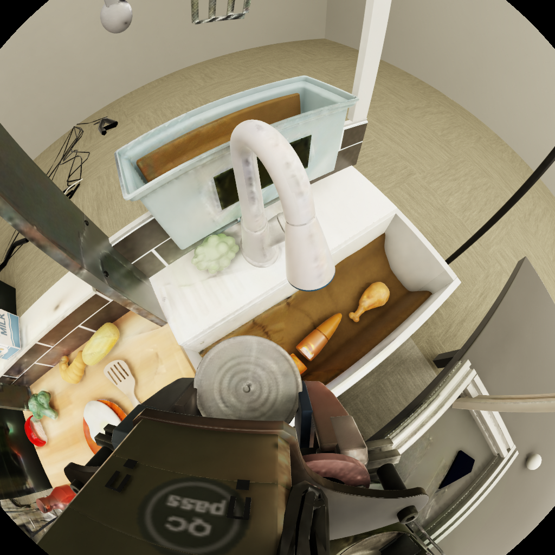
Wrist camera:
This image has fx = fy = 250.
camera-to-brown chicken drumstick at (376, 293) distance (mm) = 410
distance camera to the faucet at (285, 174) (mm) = 123
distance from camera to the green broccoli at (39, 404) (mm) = 220
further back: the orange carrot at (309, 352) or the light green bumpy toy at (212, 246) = orange carrot
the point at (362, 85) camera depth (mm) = 244
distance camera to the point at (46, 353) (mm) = 235
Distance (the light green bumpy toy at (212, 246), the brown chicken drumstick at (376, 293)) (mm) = 286
